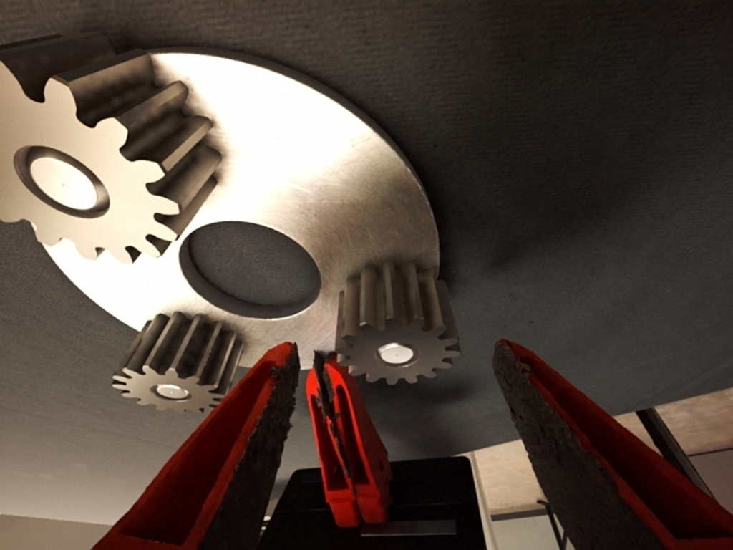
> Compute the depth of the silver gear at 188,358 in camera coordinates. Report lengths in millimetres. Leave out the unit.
121
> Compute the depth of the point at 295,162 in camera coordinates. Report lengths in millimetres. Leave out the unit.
83
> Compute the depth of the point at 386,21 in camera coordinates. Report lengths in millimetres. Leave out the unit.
69
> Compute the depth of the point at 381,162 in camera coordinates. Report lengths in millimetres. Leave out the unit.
83
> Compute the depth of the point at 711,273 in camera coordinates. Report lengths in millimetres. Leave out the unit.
124
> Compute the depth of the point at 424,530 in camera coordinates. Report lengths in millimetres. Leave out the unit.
137
